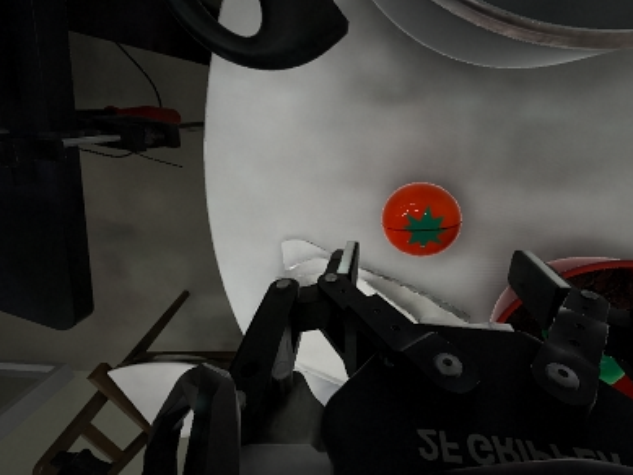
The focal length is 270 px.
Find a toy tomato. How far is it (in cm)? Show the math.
Position in the image: (410, 207)
Endpoints: (382, 219), (461, 219)
Size in the image = 461 - 382 = 79 px
Physical size ≈ 5.7 cm
Depth = focal length * physical size / size in the image = 270 * 5.7 / 79 = 19.5 cm
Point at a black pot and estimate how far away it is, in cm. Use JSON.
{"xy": [287, 39], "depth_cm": 10.5}
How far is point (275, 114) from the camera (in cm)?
22.1
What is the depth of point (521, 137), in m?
0.21
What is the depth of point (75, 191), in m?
0.23
